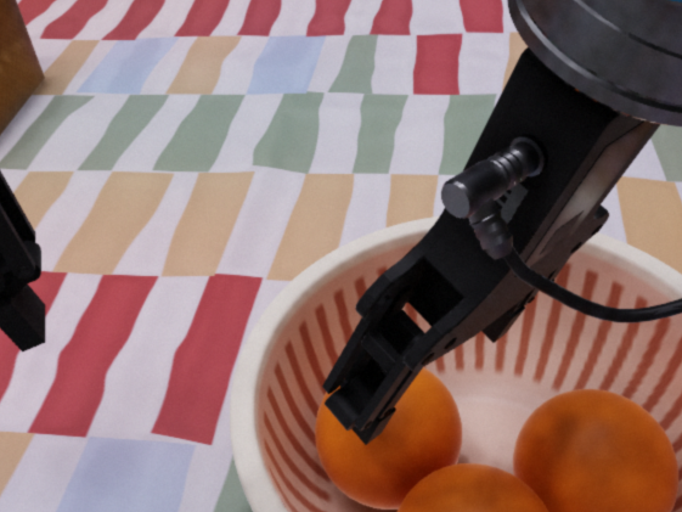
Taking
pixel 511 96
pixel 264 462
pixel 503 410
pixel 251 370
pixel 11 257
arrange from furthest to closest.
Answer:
pixel 503 410 > pixel 251 370 > pixel 264 462 > pixel 11 257 > pixel 511 96

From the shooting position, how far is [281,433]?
0.297 metres

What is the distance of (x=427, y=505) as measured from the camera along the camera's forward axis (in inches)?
10.13

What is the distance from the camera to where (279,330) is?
0.298m

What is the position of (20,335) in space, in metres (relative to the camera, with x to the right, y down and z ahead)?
(-0.100, 0.025, 0.230)

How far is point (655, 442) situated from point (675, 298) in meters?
0.059

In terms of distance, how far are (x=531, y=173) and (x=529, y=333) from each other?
0.673ft

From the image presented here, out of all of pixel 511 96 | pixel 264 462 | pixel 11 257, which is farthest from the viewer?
pixel 264 462

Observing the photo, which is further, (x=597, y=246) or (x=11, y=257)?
(x=597, y=246)

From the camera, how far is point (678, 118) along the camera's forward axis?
0.137 m

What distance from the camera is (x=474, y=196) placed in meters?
0.147

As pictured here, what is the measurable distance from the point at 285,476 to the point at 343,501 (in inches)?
1.74

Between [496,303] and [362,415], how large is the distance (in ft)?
0.170

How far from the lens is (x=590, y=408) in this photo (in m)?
0.277

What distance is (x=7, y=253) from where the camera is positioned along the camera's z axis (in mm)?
211

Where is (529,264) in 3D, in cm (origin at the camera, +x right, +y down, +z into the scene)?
(5.0, 0.2, 19.7)

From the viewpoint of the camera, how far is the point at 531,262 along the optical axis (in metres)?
0.197

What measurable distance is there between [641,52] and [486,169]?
0.036 m

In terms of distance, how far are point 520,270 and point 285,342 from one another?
0.164 meters

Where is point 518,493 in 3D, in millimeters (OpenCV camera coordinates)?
(62, 83, 258)

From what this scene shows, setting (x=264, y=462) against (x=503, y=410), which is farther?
(x=503, y=410)

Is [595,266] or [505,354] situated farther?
[505,354]

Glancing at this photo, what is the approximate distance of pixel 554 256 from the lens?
0.714 ft
